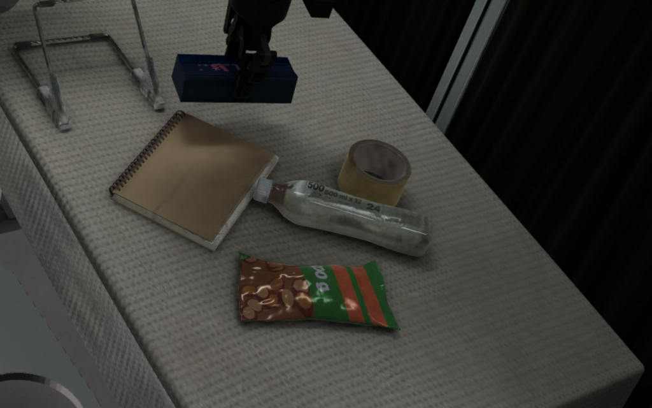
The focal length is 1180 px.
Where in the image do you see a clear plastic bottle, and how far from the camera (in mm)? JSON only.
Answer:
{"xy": [412, 226], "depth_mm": 1531}

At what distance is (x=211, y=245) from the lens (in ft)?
4.782

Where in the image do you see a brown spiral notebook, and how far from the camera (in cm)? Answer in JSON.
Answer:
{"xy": [179, 169], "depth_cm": 153.2}

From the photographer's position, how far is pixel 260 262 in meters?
1.449

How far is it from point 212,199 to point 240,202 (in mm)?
38

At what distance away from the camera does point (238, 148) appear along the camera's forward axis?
62.87 inches

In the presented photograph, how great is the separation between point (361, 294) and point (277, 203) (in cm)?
17.1

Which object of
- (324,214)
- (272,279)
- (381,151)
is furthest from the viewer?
(381,151)

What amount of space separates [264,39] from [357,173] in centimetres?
22.0

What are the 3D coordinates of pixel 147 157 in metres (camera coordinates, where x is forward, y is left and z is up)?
(1.530, 0.231, 0.060)

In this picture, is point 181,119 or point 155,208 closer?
point 155,208

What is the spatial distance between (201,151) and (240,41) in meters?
0.158

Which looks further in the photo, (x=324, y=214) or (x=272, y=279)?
(x=324, y=214)

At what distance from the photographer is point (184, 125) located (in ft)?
5.241

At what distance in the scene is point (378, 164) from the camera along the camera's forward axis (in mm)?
1650

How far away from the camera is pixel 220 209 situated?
4.925 feet

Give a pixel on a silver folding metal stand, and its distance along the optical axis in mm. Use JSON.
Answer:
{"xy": [146, 86], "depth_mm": 1633}

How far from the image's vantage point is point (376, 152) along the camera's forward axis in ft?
5.371

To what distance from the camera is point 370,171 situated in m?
1.660

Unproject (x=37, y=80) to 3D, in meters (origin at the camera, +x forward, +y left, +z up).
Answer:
(1.584, 0.387, 0.165)
